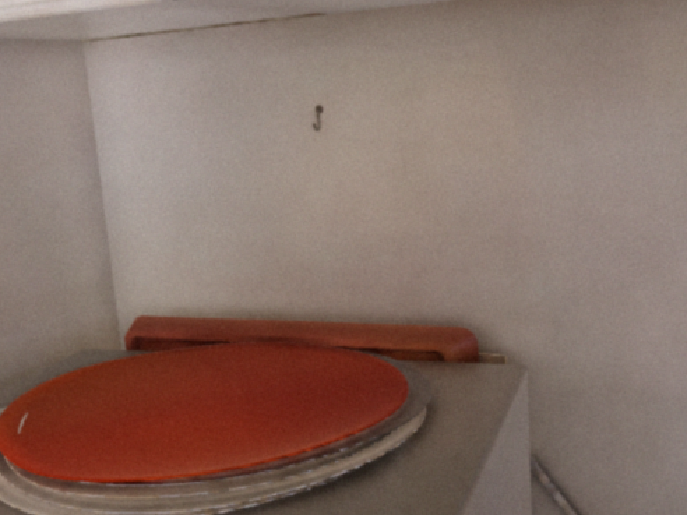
* **farther one between the greyish round disc at 259,480 and the red round mat at 67,429:** the red round mat
* **the red round mat at 67,429–the greyish round disc at 259,480 distance:** 22.9 cm
* **depth at the spot at pixel 218,411:** 82.1 cm
* **the spot at pixel 495,309 depth value:** 98.5 cm
* **the spot at pixel 205,197/the spot at pixel 231,390 farther from lens:** the spot at pixel 205,197
